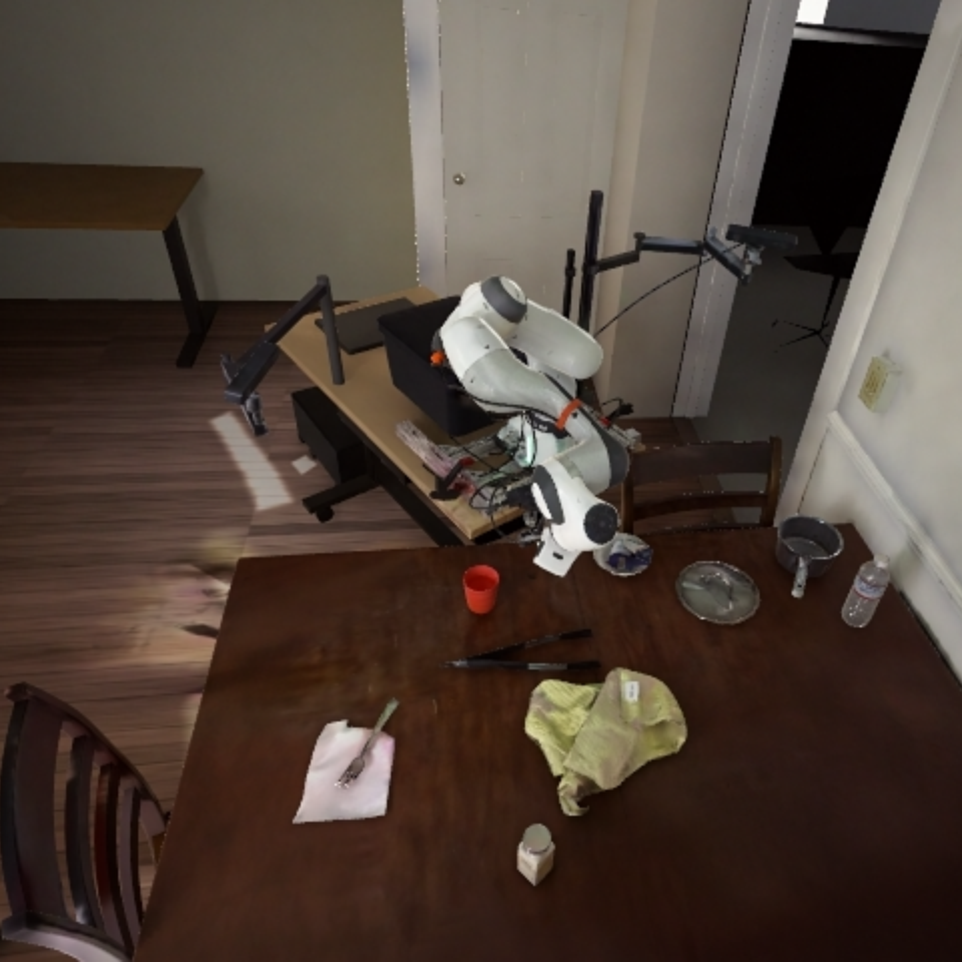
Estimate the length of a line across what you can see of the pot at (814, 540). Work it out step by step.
Actual size: about 15.5 cm
Edges: (777, 525), (825, 572)
Size in pixels = sqrt((825 - 777)^2 + (572 - 525)^2) = 67 px
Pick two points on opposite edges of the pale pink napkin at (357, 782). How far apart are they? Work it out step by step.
Actual size: about 15.1 cm
Edges: (308, 768), (388, 791)
Size in pixels = sqrt((388 - 308)^2 + (791 - 768)^2) = 83 px
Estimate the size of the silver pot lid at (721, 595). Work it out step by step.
Actual size: about 18.6 cm
Edges: (690, 565), (745, 619)
Size in pixels = sqrt((745 - 690)^2 + (619 - 565)^2) = 77 px
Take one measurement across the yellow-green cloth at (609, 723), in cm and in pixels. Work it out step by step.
Actual size: about 27.0 cm
Edges: (545, 756), (671, 693)
Size in pixels = sqrt((671 - 545)^2 + (756 - 693)^2) = 141 px
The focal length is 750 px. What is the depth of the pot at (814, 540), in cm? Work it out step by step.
Depth = focal length * actual size / size in pixels = 750 * 15.5 / 67 = 173.5 cm
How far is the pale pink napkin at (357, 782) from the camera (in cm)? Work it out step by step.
Depth = focal length * actual size / size in pixels = 750 * 15.1 / 83 = 136.4 cm
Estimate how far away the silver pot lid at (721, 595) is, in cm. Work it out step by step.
Depth = focal length * actual size / size in pixels = 750 * 18.6 / 77 = 181.2 cm
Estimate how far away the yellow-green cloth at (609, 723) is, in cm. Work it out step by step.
Depth = focal length * actual size / size in pixels = 750 * 27.0 / 141 = 143.6 cm
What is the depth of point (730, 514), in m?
3.132
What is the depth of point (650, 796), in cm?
133.8
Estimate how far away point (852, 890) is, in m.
1.240
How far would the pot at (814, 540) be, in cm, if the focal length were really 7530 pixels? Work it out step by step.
Depth = focal length * actual size / size in pixels = 7530 * 15.5 / 67 = 1742.0 cm
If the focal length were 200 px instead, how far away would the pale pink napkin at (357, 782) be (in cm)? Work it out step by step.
Depth = focal length * actual size / size in pixels = 200 * 15.1 / 83 = 36.4 cm
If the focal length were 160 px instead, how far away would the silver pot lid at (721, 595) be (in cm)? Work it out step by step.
Depth = focal length * actual size / size in pixels = 160 * 18.6 / 77 = 38.6 cm
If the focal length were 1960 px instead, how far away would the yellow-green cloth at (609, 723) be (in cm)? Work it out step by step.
Depth = focal length * actual size / size in pixels = 1960 * 27.0 / 141 = 375.3 cm
